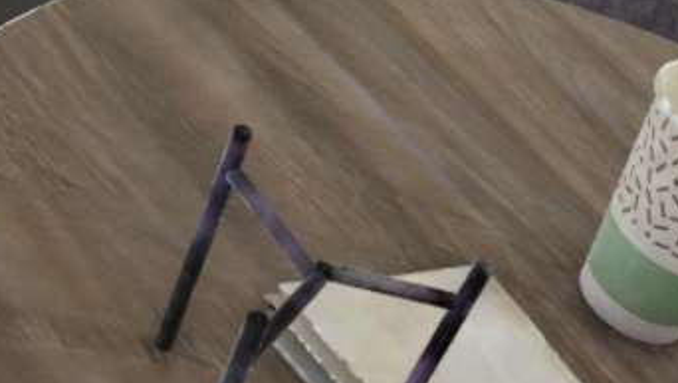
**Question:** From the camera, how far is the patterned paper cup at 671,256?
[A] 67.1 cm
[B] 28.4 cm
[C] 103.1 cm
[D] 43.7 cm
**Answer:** [A]

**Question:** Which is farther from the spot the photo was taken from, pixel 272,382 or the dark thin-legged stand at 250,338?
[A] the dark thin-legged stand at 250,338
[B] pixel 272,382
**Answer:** [B]

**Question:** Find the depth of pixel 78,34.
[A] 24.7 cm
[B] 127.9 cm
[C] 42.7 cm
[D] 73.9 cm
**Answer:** [D]

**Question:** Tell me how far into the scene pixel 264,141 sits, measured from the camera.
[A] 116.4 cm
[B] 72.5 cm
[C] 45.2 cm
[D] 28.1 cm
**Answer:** [B]

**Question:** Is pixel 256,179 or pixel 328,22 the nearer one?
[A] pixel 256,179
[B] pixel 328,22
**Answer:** [A]

